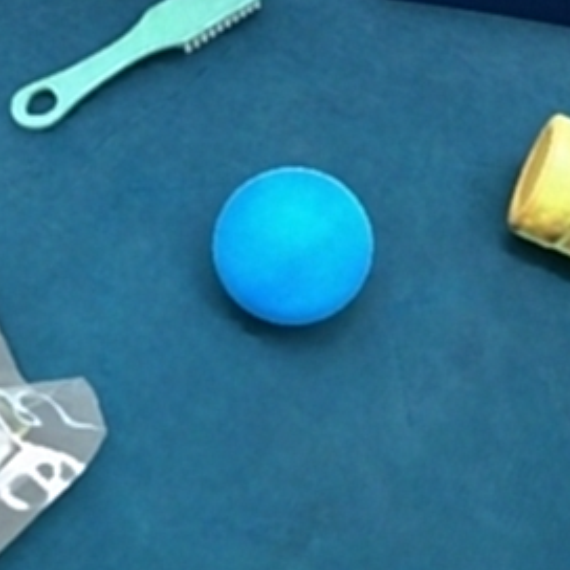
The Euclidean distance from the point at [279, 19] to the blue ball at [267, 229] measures 0.192 metres.
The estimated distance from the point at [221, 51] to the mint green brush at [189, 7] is 0.032 metres.
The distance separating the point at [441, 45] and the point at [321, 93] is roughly 0.092 metres.
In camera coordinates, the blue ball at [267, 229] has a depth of 0.236 metres.
